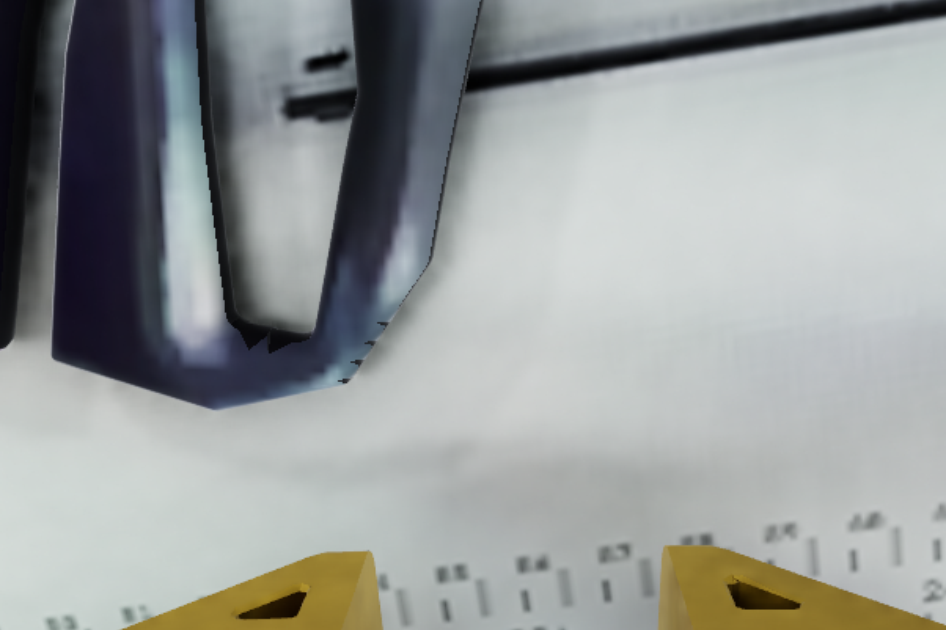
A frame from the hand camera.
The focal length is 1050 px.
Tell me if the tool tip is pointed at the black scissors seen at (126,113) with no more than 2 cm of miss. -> No.
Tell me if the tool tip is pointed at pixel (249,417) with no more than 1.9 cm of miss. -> No.
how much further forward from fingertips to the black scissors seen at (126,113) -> 3.6 cm.
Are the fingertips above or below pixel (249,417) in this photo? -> Below.
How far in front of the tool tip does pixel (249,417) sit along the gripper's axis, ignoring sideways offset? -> 3.6 cm.
